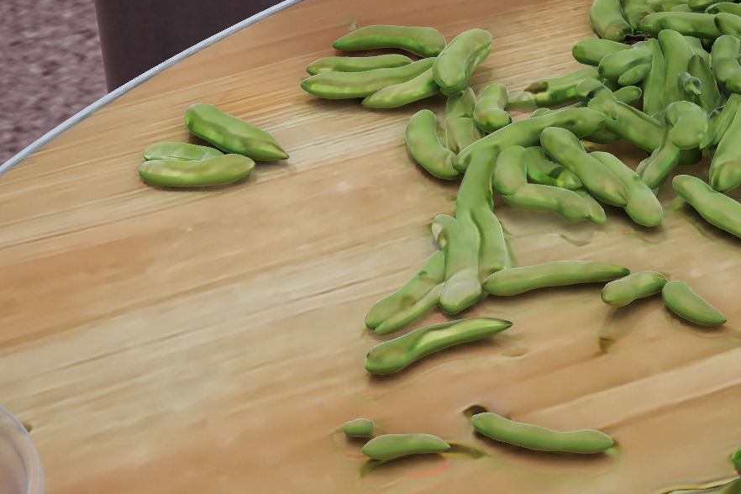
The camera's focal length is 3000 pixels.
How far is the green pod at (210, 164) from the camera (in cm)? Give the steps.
Real size ≈ 4.6 cm
Edge pixels: (142, 164), (255, 164)
Size in pixels = 255 - 142 = 113 px
Distance = focal length * real size / size in pixels = 3000 * 4.6 / 113 = 122.1 cm
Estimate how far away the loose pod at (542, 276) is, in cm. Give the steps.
Real size ≈ 5.1 cm
Edge pixels: (481, 286), (618, 265)
Size in pixels = sqrt((618 - 481)^2 + (286 - 265)^2) = 139 px
Distance = focal length * real size / size in pixels = 3000 * 5.1 / 139 = 110.1 cm
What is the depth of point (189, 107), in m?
1.222
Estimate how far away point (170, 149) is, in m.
1.209
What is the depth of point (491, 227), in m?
1.139
